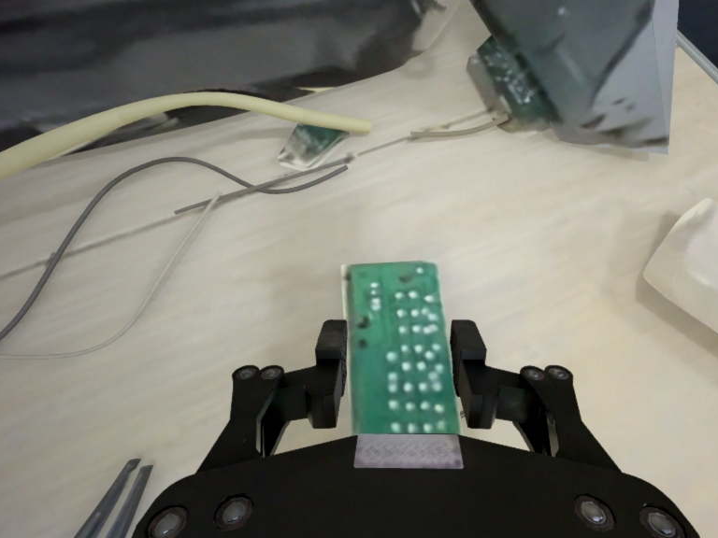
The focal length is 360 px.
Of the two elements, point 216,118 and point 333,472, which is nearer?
point 333,472

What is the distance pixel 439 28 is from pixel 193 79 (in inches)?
5.17

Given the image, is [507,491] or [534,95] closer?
[507,491]

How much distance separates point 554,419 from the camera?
0.080 metres

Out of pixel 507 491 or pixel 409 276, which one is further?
pixel 409 276

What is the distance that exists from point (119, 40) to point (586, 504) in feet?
0.652

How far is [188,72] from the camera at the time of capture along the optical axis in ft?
0.530

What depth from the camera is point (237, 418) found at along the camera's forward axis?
3.39 inches

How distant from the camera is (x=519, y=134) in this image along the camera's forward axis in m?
0.189

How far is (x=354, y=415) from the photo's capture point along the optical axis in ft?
0.385

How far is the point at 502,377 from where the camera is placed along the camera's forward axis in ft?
0.324

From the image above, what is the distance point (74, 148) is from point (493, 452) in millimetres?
228

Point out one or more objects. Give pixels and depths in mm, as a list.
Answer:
- pale yellow cable (58, 138): 145 mm
- small green block (307, 144): 190 mm
- pale wire (166, 267): 169 mm

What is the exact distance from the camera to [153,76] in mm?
159

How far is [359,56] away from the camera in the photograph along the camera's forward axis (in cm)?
18.6

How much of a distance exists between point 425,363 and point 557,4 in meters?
0.156

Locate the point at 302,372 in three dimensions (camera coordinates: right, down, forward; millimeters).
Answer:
(-16, 30, 105)

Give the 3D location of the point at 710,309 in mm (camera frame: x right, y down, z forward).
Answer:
(140, 16, 134)
